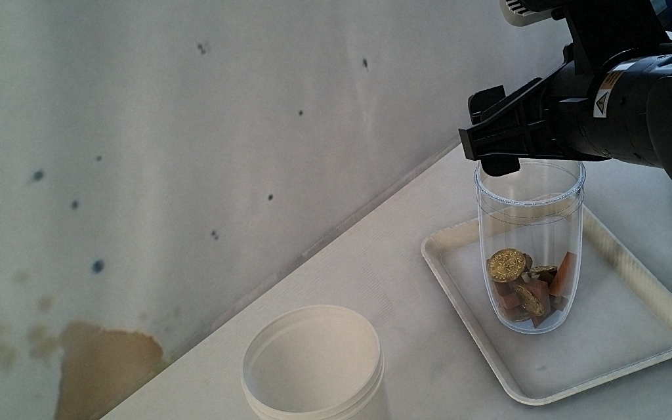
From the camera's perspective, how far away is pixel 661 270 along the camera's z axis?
716 millimetres

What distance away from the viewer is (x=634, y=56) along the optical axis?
0.41 metres

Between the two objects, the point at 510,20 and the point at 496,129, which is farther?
the point at 496,129

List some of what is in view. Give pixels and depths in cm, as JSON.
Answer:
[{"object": "clear cup", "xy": [525, 254], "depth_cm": 61.1}]

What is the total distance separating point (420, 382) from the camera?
66.5cm

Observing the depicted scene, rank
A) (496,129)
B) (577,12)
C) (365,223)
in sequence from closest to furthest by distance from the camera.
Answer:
(577,12) → (496,129) → (365,223)

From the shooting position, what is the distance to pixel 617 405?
24.02 inches

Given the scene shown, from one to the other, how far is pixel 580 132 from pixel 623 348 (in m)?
0.29

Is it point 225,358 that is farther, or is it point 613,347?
point 225,358

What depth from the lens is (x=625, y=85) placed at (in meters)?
0.38

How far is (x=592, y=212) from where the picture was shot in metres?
0.80

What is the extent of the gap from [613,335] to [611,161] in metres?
0.27

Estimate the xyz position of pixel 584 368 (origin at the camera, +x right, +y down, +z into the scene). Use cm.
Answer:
(21.0, 13.4, 64.1)

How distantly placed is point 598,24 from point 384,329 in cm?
39.1

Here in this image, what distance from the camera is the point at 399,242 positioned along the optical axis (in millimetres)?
818

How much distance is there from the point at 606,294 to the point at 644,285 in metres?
0.03

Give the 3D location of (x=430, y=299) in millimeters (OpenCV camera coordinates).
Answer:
(92, 88, 742)

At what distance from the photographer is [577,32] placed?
409 mm
